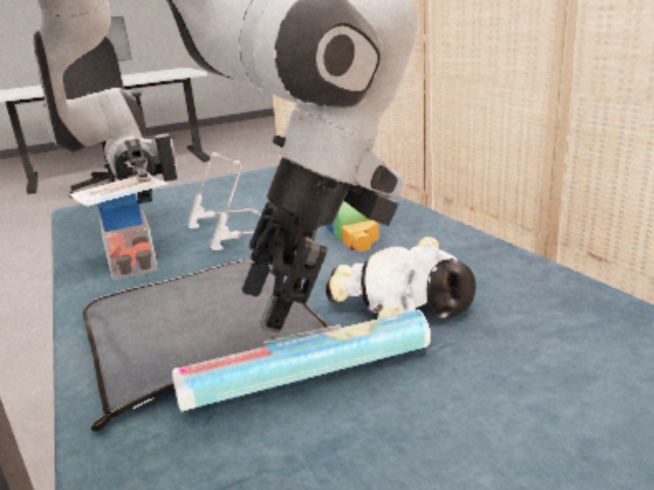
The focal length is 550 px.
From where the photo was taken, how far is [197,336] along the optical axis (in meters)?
0.716

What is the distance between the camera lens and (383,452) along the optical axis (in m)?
0.518

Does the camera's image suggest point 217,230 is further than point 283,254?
Yes

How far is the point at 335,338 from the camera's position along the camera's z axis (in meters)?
0.622

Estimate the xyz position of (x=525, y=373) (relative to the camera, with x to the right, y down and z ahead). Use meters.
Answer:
(0.216, 0.140, 0.613)

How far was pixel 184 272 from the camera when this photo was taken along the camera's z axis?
91.7cm

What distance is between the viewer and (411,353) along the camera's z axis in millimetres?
661

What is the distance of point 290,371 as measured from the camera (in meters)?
0.601

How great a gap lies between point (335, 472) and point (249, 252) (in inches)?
21.00

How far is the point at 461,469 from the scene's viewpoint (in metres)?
0.495

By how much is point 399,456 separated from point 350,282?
27.9cm

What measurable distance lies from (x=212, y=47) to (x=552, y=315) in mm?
526

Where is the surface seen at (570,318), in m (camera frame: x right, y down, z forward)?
(0.305, 0.093, 0.708)

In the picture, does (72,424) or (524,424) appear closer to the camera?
(524,424)

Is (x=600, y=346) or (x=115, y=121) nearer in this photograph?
(x=600, y=346)

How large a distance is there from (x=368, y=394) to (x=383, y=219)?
0.192 m

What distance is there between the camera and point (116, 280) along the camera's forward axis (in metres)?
0.906
